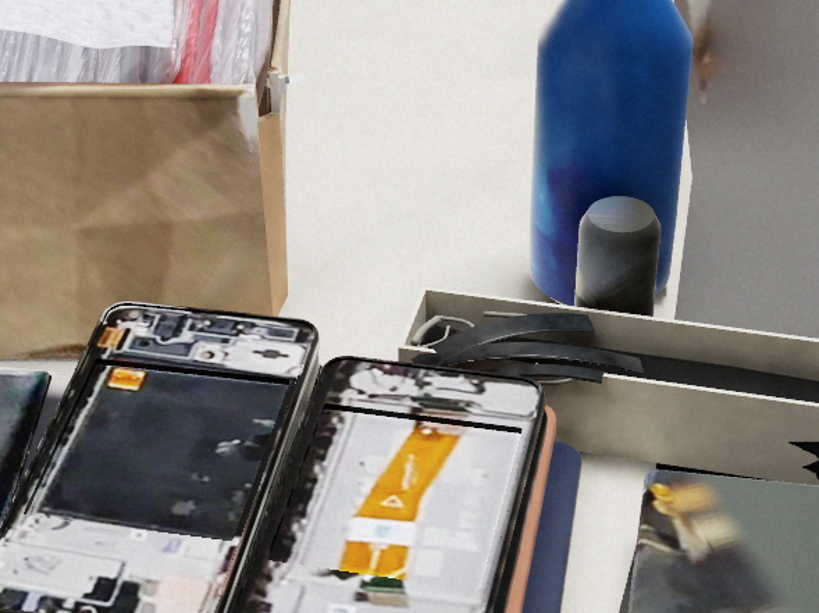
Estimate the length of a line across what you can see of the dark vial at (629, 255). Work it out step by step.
Real size ≈ 2.7 cm
Endpoints: (578, 251), (658, 258)
Size in pixels = √((658 - 578)² + (258 - 251)²) = 80 px
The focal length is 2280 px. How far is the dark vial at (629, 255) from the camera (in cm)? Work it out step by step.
Depth = focal length · real size / size in pixels = 2280 · 2.7 / 80 = 77.0 cm
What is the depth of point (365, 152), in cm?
91.9
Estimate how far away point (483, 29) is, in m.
0.989
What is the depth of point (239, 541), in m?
0.675
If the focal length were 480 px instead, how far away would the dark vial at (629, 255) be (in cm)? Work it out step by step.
Depth = focal length · real size / size in pixels = 480 · 2.7 / 80 = 16.2 cm
